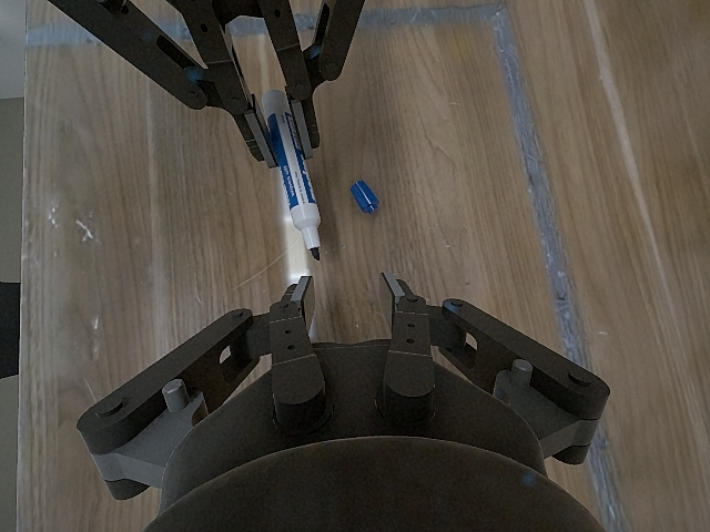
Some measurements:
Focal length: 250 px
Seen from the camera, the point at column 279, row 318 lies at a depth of 103 mm.
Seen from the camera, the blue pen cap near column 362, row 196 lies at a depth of 215 mm.
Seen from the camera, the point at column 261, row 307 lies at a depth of 218 mm.
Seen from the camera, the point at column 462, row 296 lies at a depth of 225 mm.
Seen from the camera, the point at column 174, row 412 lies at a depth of 70 mm.
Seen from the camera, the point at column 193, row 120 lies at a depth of 235 mm.
